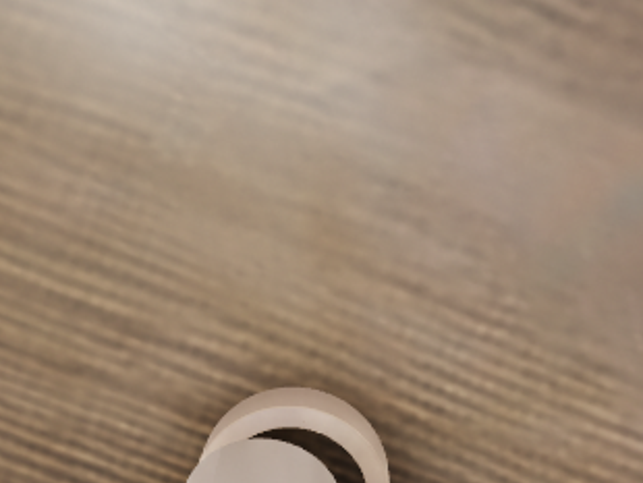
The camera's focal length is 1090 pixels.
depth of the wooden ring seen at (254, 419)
21.5 centimeters.

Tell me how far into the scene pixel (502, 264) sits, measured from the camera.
It's roughly 22.5 centimeters from the lens.

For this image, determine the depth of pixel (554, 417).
Approximately 22.9 centimeters.

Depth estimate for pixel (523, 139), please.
The camera is 22.1 centimeters from pixel (523, 139).

